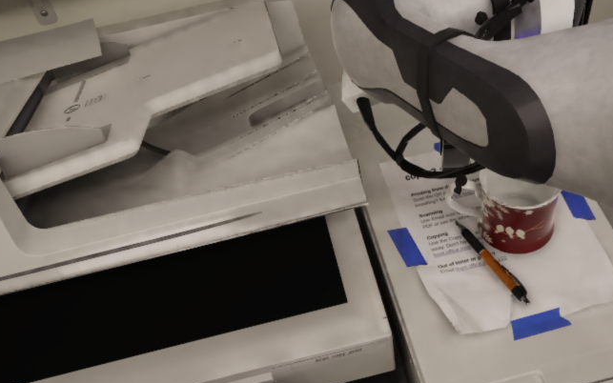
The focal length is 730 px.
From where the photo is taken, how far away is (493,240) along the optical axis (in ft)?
2.86

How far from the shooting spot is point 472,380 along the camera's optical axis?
0.78 meters

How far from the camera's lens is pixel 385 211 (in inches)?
36.97

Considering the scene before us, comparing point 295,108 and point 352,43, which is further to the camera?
point 295,108

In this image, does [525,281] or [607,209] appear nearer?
[525,281]

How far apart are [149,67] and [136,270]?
9.83 inches

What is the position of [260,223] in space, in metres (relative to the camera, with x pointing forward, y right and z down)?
(0.680, -0.042, 0.030)

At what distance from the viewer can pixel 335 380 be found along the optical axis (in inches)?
34.09

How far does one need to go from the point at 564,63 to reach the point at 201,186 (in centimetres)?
49.6

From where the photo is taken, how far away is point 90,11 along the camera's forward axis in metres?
1.15

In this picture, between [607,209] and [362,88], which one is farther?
[607,209]

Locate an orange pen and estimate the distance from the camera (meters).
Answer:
(491, 265), 0.854 meters

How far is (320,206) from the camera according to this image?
682 mm

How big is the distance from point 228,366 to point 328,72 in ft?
2.21

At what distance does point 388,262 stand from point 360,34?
45.0 cm

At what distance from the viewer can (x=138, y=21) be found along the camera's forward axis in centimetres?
100.5

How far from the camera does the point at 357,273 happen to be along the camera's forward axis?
34.19 inches

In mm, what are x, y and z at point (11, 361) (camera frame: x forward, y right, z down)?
(858, -342, 198)
